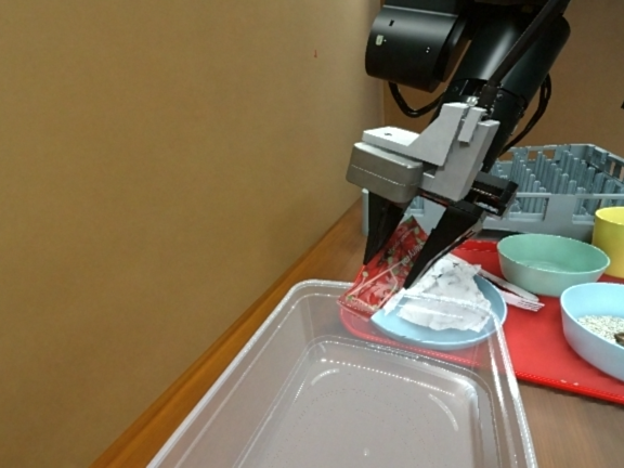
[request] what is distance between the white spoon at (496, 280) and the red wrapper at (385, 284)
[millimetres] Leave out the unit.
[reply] 282
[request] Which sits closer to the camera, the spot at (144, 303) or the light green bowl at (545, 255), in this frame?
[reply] spot at (144, 303)
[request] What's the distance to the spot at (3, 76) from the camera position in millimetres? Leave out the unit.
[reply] 190
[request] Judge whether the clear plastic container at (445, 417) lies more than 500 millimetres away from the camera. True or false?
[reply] false
